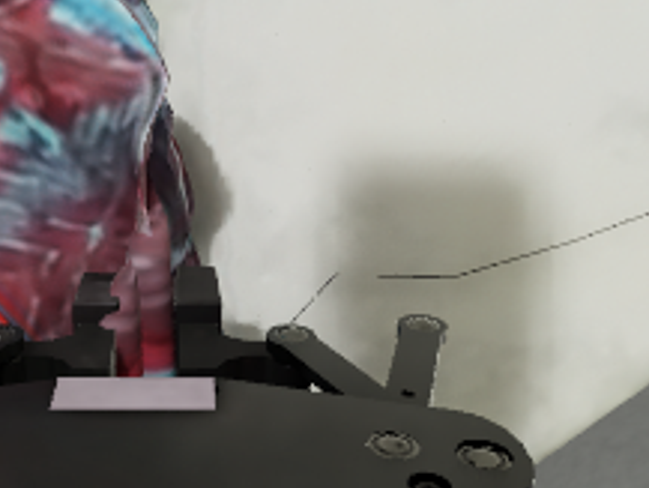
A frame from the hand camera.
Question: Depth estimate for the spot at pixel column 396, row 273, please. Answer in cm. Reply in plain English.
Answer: The depth of the spot at pixel column 396, row 273 is 22.7 cm.

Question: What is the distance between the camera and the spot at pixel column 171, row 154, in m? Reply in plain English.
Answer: Measured from the camera, the spot at pixel column 171, row 154 is 0.209 m away.

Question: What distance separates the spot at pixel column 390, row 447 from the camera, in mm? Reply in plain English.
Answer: The estimated depth of the spot at pixel column 390, row 447 from the camera is 112 mm.

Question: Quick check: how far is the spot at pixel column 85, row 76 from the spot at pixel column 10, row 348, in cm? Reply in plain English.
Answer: The 3D distance between the spot at pixel column 85, row 76 and the spot at pixel column 10, row 348 comes to 4.6 cm.

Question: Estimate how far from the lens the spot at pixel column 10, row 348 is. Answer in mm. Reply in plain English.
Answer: The depth of the spot at pixel column 10, row 348 is 138 mm.

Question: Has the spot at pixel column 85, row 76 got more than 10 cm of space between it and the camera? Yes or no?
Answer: Yes.

